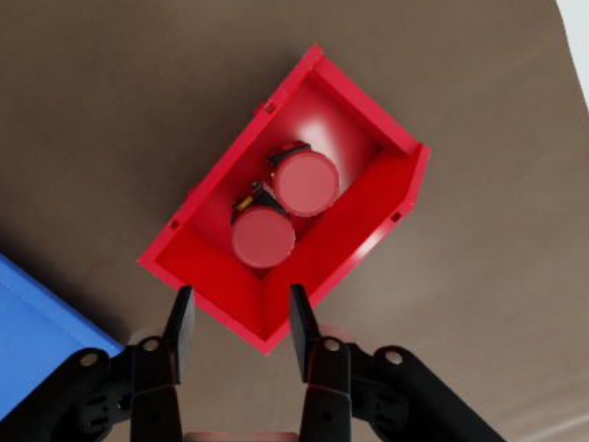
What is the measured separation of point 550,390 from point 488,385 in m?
0.06

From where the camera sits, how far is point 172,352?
110mm

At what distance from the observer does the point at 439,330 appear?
34.0 cm

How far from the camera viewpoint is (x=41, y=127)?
210 millimetres

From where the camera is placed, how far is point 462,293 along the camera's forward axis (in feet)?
1.08

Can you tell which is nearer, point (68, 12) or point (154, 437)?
point (154, 437)

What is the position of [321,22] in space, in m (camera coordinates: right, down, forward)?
(0.018, -0.155, 0.224)

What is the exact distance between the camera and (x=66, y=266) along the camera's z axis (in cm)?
25.5

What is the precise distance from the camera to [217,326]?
301mm

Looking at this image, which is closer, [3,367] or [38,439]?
[38,439]

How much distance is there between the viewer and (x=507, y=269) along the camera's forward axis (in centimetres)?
32.5

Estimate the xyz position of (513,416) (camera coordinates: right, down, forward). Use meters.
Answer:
(0.213, 0.193, 0.388)

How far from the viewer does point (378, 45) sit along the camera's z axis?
0.24m

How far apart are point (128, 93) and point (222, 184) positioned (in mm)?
107

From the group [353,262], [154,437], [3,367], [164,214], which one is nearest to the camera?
[154,437]

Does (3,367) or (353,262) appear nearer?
(353,262)

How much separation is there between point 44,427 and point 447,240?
12.06 inches

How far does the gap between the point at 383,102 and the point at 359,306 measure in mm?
187

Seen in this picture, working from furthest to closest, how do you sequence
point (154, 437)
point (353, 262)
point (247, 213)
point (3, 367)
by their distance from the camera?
point (3, 367)
point (353, 262)
point (247, 213)
point (154, 437)

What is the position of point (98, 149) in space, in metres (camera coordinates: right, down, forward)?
(-0.167, -0.061, 0.225)

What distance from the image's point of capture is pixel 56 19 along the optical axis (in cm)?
18.6

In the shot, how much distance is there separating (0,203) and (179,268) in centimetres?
18.6

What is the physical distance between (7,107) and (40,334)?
0.21m
